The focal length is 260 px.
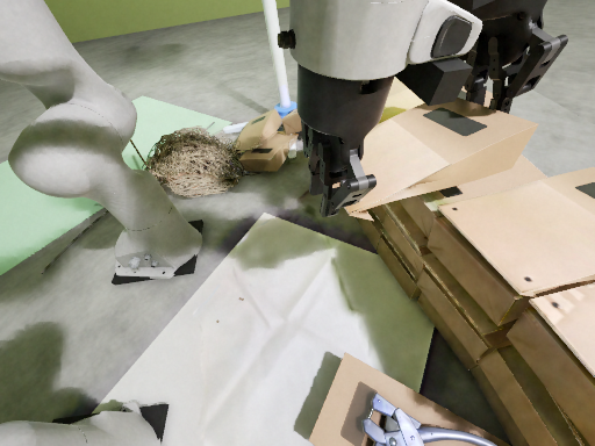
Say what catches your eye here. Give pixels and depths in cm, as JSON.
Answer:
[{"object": "silver hand hole puncher", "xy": [407, 430], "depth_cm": 34.3}]

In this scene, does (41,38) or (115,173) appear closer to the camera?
(41,38)

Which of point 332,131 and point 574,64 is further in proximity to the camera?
point 574,64

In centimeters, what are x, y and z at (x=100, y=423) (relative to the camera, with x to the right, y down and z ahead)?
(-28.2, 28.7, 36.7)

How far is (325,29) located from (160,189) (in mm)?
512

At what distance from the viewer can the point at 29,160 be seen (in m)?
0.337

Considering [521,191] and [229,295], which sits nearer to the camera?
[521,191]

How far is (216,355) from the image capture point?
0.507m

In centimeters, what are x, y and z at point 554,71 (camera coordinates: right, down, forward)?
(112.4, -66.2, 112.0)

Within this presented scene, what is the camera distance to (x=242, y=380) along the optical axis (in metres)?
0.474

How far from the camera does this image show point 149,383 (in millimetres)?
488

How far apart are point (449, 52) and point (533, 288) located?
0.229 meters

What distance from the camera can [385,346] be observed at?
0.484 meters

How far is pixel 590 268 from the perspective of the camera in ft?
0.825

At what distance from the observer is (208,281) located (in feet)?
2.037

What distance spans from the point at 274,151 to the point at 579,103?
1126 millimetres

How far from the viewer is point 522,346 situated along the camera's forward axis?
279 mm

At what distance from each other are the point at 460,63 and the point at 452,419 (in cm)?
44.3
